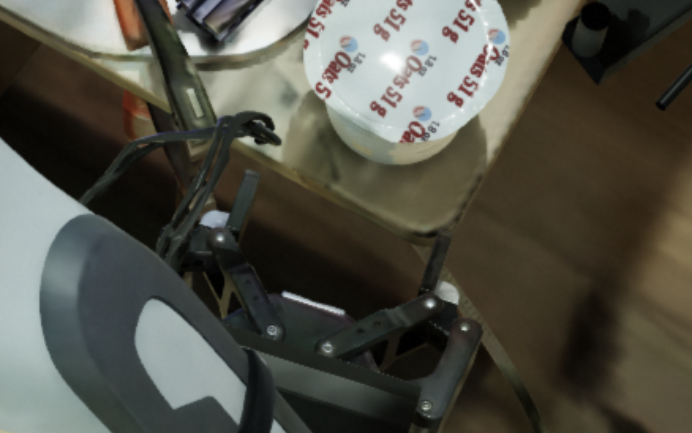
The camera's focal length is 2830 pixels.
* **distance camera to the spot at column 256, row 54:** 144 centimetres
* **the spot at column 642, row 109 camera depth:** 223 centimetres
* **shallower of the spot at column 408, row 266 and the spot at column 81, row 338:** the spot at column 81, row 338
